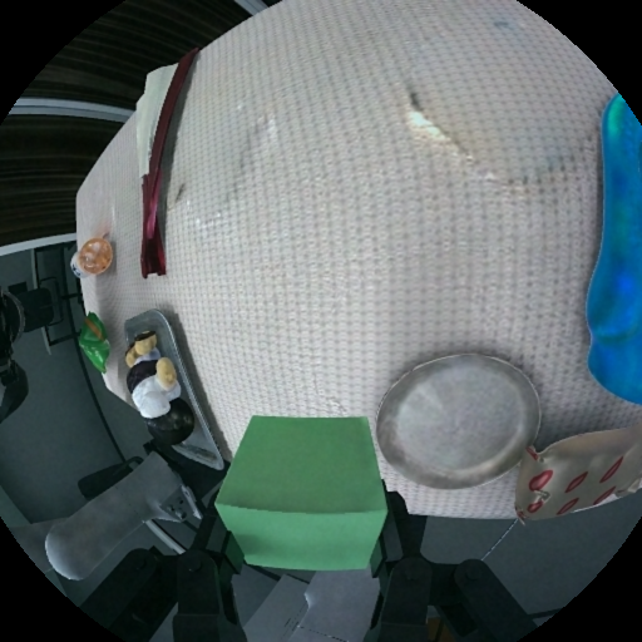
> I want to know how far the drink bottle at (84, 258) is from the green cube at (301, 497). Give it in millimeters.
Approx. 495 millimeters
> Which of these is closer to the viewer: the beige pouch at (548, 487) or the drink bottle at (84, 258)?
The beige pouch
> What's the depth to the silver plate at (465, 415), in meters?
Approx. 0.17 meters
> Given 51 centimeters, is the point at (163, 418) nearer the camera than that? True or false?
True
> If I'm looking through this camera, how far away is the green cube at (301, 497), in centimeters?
Approx. 6 centimeters
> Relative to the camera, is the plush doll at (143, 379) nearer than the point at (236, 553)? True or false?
False
